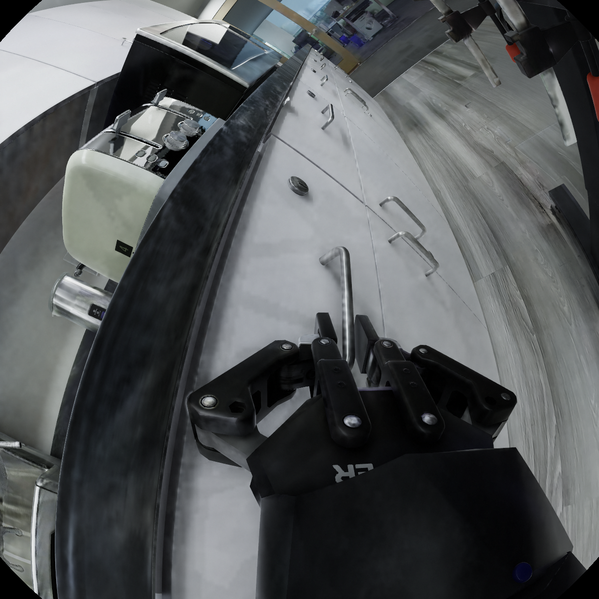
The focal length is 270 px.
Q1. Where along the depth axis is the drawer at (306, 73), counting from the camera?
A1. 608 mm.

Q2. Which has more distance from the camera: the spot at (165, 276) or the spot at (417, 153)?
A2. The spot at (417, 153).

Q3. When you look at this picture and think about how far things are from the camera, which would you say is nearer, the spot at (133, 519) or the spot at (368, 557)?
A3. The spot at (368, 557).

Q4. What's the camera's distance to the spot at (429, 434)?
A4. 68 mm.

